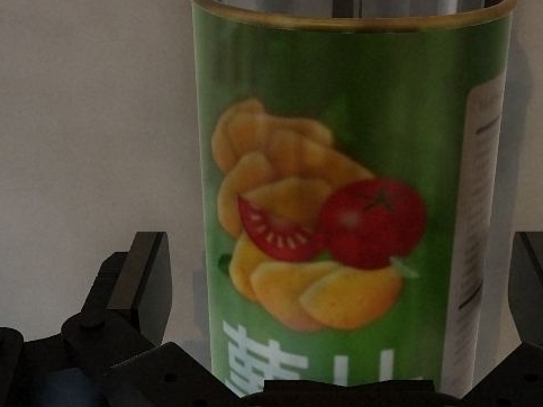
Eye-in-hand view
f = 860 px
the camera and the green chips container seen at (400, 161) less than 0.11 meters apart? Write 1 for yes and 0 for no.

0

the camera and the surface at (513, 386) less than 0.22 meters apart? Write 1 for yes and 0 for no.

1

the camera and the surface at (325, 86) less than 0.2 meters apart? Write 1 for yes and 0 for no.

1

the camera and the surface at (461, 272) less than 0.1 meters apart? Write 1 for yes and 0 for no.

0

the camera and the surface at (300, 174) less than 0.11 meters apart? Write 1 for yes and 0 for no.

0

